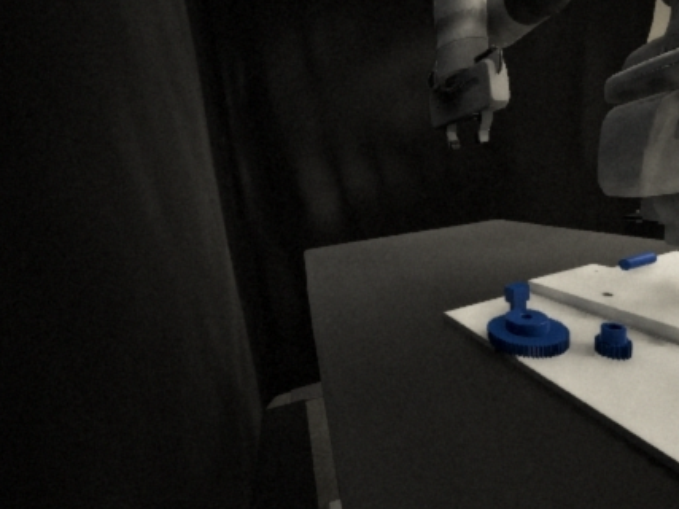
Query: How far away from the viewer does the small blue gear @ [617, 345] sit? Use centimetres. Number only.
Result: 20.6
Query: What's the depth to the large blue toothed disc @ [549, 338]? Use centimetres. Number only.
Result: 23.2
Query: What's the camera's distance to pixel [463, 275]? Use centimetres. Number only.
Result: 45.6
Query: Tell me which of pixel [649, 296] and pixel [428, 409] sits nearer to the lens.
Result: pixel [428, 409]
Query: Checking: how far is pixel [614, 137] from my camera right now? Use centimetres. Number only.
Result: 22.2
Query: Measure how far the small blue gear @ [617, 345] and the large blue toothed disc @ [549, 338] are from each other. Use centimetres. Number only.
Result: 4.3
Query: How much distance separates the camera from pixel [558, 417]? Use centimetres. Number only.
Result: 17.9
